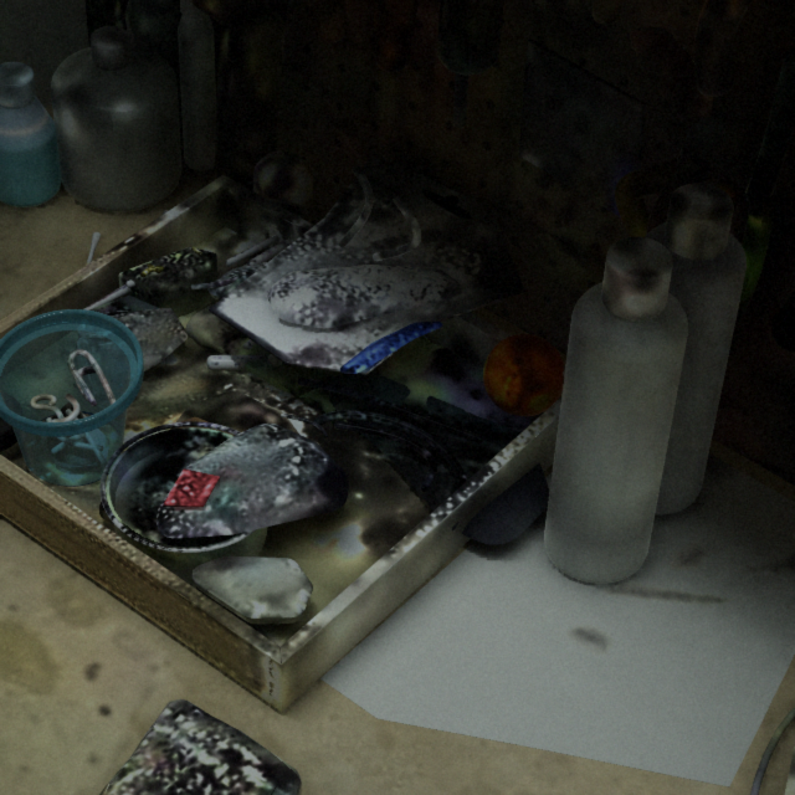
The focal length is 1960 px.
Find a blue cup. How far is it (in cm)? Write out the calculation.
Pixel: (49, 378)
Edge pixels: (72, 309), (72, 486)
Apparent span = 486 - 309 = 177 px
Physical span ≈ 8.6 cm
Depth = focal length · physical span / apparent span = 1960 · 8.6 / 177 = 95.2 cm
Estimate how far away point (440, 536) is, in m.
0.917
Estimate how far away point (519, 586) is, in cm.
93.1
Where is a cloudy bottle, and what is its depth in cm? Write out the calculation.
Pixel: (142, 131)
Edge pixels: (110, 26), (121, 212)
Apparent span = √((121 - 110)² + (212 - 26)²) = 186 px
Physical span ≈ 10.5 cm
Depth = focal length · physical span / apparent span = 1960 · 10.5 / 186 = 110.6 cm
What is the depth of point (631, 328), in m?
0.829
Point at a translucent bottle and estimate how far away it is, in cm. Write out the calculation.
Pixel: (616, 364)
Edge pixels: (557, 426), (668, 443)
Apparent span = √((668 - 557)² + (443 - 426)²) = 112 px
Physical span ≈ 5.0 cm
Depth = focal length · physical span / apparent span = 1960 · 5.0 / 112 = 87.5 cm
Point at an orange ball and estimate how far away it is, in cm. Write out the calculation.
Pixel: (518, 388)
Edge pixels: (523, 334), (523, 416)
Apparent span = 416 - 334 = 82 px
Physical span ≈ 4.1 cm
Depth = focal length · physical span / apparent span = 1960 · 4.1 / 82 = 98.0 cm
